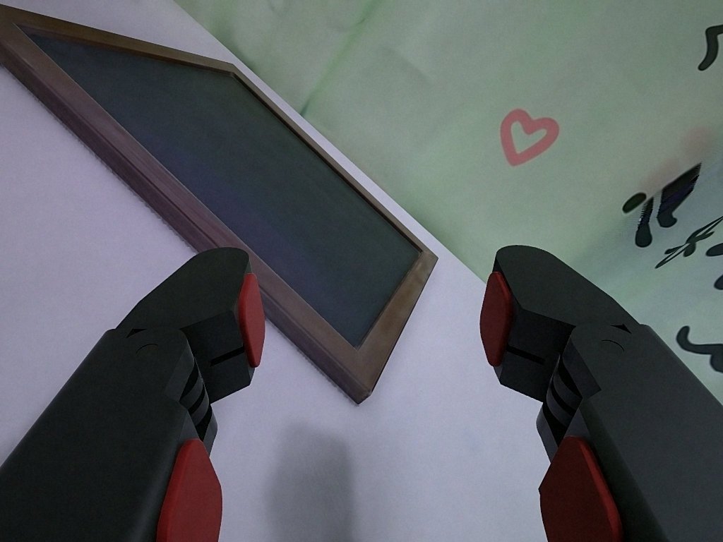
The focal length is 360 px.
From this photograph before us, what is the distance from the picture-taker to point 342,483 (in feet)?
0.669

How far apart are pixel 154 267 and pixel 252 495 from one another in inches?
5.59

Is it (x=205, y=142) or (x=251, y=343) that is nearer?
(x=251, y=343)

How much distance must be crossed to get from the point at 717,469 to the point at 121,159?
0.316 m

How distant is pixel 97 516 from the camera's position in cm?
6.7

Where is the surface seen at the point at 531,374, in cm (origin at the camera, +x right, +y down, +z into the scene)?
(6.2, 3.8, 13.1)

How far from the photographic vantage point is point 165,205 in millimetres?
247

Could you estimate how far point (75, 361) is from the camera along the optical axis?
162 millimetres

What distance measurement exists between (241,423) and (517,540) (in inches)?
8.61

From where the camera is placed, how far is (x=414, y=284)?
0.399 metres

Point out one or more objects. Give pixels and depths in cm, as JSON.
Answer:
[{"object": "brown framed black chalkboard", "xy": [161, 95], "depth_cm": 34.2}]

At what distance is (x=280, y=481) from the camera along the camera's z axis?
0.601 ft

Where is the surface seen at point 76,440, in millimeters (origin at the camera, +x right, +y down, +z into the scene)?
(-64, 38, 81)

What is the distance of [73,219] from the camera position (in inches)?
8.24

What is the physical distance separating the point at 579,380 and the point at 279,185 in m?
0.327

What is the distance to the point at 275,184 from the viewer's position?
364 millimetres

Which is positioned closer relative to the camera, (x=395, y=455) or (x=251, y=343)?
(x=251, y=343)

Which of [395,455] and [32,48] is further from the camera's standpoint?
[32,48]
